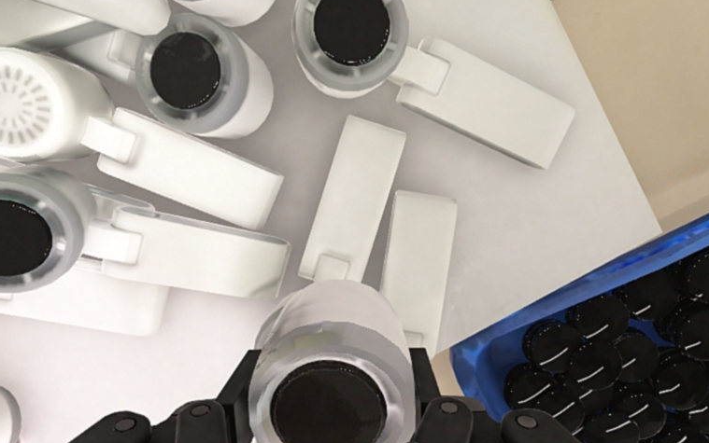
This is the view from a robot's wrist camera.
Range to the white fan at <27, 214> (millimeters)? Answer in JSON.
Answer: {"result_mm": 185}
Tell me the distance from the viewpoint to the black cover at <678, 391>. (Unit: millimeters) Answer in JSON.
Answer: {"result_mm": 282}
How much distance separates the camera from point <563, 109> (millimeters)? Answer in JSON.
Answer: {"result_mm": 230}
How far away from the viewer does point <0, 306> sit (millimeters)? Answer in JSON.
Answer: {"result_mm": 241}
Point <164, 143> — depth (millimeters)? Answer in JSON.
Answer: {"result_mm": 228}
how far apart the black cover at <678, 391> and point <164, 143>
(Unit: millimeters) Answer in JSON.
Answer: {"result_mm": 375}
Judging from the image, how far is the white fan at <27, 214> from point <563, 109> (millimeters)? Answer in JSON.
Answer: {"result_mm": 279}
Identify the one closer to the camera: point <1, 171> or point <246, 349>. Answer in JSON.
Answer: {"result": "point <1, 171>"}
